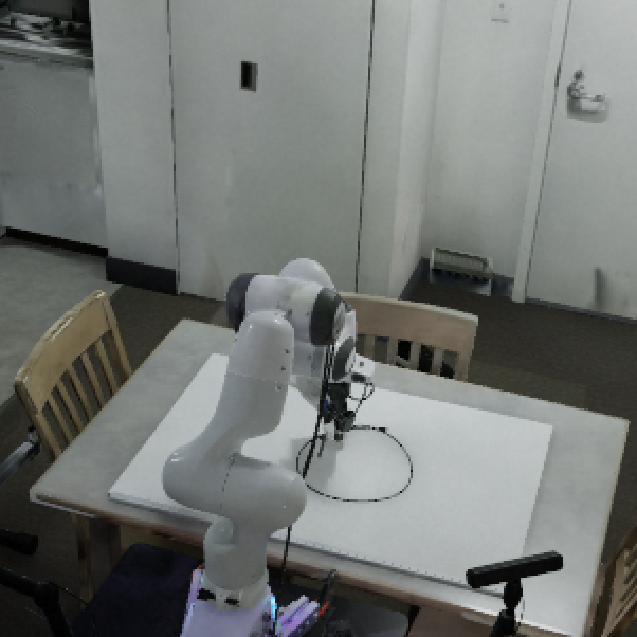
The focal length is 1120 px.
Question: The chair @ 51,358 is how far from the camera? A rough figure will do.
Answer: approximately 2.7 m

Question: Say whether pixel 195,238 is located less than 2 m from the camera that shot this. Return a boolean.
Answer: false

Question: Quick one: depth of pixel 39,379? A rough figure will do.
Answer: approximately 2.6 m

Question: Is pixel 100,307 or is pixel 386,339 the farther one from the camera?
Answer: pixel 386,339

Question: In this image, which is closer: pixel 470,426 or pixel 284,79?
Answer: pixel 470,426

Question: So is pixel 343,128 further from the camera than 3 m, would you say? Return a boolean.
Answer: true

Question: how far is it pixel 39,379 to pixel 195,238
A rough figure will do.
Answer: approximately 1.9 m

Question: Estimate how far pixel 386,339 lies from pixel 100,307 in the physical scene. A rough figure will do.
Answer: approximately 1.7 m

